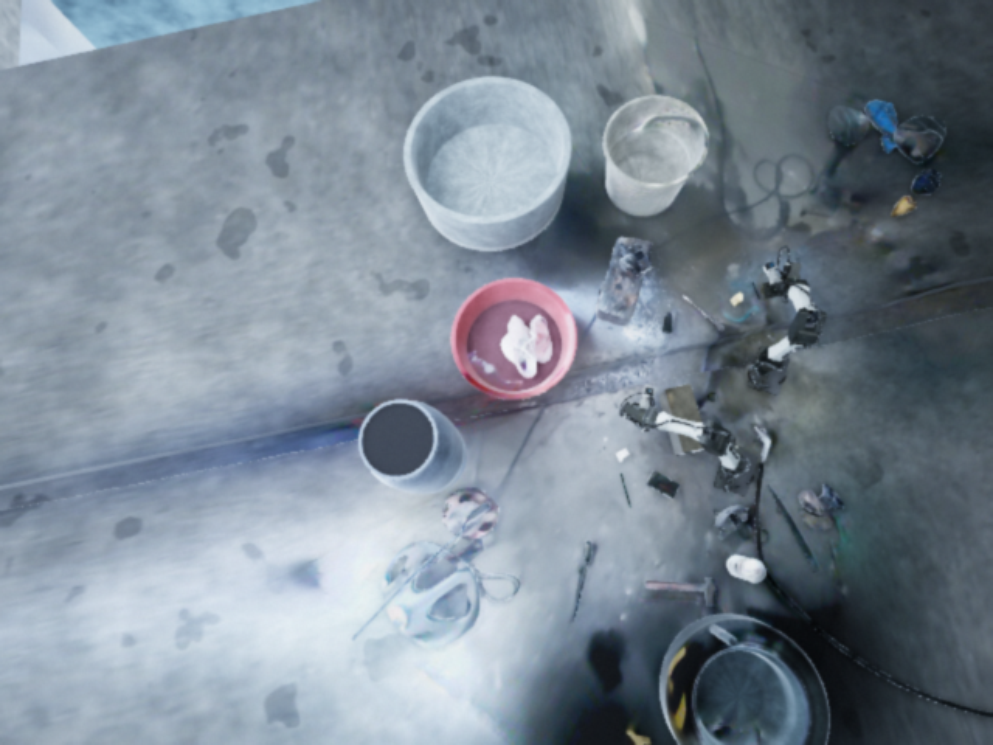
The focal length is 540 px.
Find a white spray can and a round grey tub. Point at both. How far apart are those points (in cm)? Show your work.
White spray can: at (754, 570), depth ~ 195.7 cm
Round grey tub: at (506, 135), depth ~ 267.0 cm
Offset in the image plane ~ 209.5 cm
Depth offset = 267.0 - 195.7 = 71.3 cm
Straight-line distance = sqrt(offset in the image plane**2 + depth offset**2) = sqrt(209.5**2 + 71.3**2) = 221.3 cm
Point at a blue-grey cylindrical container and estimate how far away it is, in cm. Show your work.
Location: (413, 438)
Edges: (393, 487), (432, 408)
Size in pixels = sqrt((432 - 393)**2 + (487 - 408)**2) = 88 px
Real size ~ 29.1 cm
Distance = focal length * real size / size in pixels = 540 * 29.1 / 88 = 178.6 cm
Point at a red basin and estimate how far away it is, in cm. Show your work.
Location: (492, 317)
Edges: (470, 382), (557, 294)
Size in pixels = sqrt((557 - 470)**2 + (382 - 294)**2) = 124 px
Real size ~ 53.1 cm
Distance = focal length * real size / size in pixels = 540 * 53.1 / 124 = 231.2 cm
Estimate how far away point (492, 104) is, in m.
2.569
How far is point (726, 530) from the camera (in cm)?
214.4
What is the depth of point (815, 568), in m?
2.134
